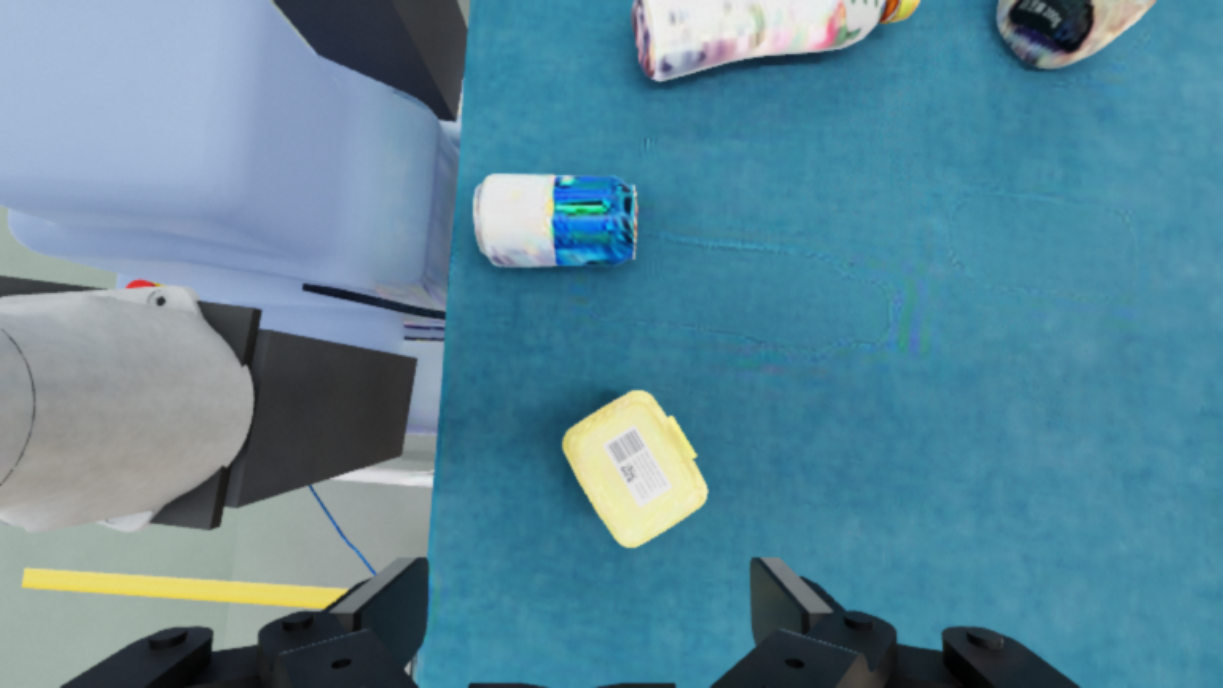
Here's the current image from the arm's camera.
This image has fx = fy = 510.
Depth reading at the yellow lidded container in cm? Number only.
33.3
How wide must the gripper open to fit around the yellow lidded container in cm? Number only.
7.6
